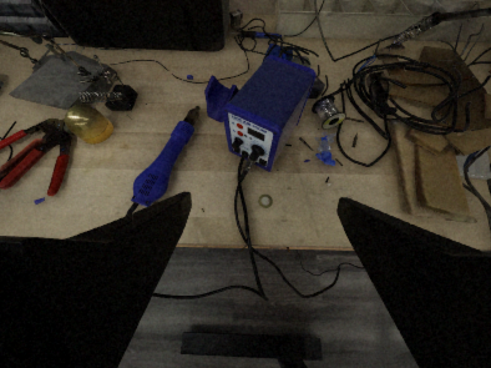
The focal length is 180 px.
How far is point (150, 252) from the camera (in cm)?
7.1
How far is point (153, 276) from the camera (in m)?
0.075
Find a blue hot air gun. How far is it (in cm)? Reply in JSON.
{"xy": [160, 171], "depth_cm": 33.6}
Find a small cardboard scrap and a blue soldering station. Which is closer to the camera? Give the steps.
Small cardboard scrap: pixel (425, 140), depth ≈ 37.9 cm
Blue soldering station: pixel (277, 79), depth ≈ 30.2 cm
Depths: 30.2 < 37.9
Answer: blue soldering station
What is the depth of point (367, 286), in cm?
107.7
